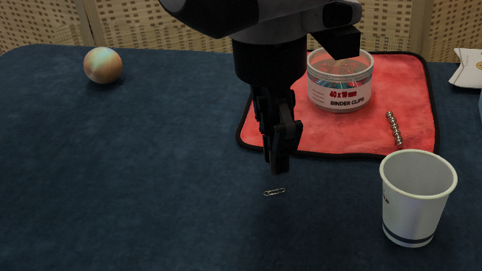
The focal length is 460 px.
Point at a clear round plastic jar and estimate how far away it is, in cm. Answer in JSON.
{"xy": [328, 90], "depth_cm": 69.2}
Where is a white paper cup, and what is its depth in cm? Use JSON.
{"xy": [414, 216], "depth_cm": 46.3}
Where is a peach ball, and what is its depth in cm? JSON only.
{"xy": [102, 70], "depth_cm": 78.5}
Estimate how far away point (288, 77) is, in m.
0.44
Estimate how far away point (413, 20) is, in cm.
135.9
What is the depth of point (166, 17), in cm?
140.6
